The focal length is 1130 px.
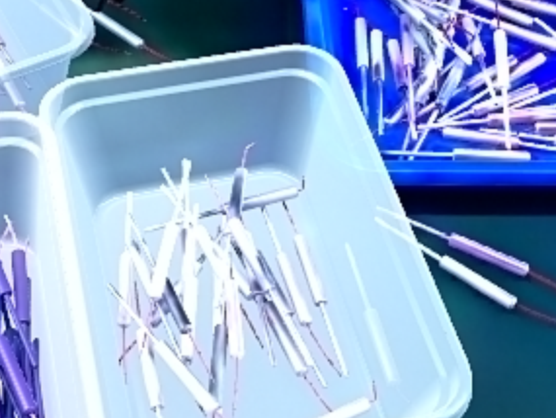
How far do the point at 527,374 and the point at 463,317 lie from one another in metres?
0.04

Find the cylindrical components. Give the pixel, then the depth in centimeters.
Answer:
(235, 284), 48.7 centimeters

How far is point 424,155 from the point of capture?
54.9 centimetres

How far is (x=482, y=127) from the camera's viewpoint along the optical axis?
0.57 m

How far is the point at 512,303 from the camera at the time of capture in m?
0.50

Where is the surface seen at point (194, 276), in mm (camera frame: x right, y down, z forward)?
(-36, 29, 493)

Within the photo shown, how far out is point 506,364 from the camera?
49.0 centimetres

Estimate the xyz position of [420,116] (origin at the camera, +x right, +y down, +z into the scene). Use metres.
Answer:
(0.069, -0.046, 0.558)

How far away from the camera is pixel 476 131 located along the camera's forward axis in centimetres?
55.7

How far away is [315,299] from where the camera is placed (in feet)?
1.62

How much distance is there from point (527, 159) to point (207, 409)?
8.04 inches

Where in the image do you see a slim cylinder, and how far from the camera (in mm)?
(475, 249), 519 mm

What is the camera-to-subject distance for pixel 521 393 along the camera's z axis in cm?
48.2

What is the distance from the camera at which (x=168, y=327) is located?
0.48m
